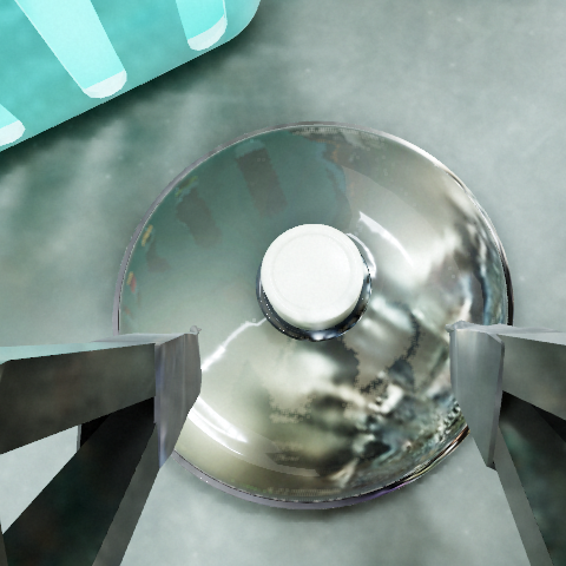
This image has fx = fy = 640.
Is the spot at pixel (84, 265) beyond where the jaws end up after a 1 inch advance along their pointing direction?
yes
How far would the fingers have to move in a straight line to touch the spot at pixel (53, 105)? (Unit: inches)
approx. 4.4 inches
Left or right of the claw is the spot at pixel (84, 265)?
left
